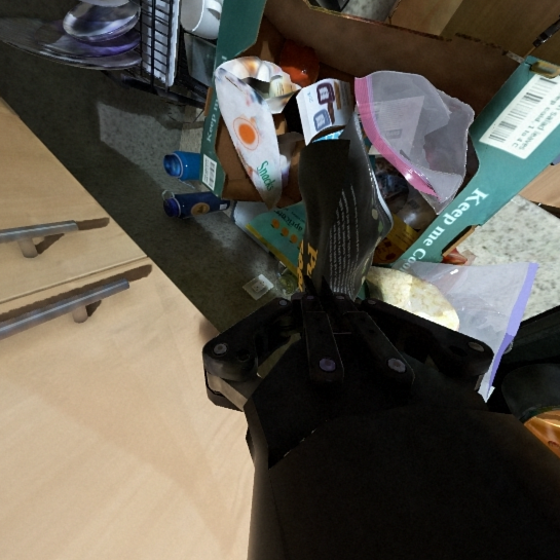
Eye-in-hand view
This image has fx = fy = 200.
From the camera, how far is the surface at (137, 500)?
15.0 centimeters.
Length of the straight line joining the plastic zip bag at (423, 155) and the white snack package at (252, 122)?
34.9 centimeters.
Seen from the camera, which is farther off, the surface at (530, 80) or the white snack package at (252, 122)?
The white snack package at (252, 122).
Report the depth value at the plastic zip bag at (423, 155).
36.9 centimeters.
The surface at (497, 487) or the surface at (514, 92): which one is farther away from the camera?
The surface at (514, 92).
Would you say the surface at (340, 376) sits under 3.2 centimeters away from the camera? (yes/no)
No.
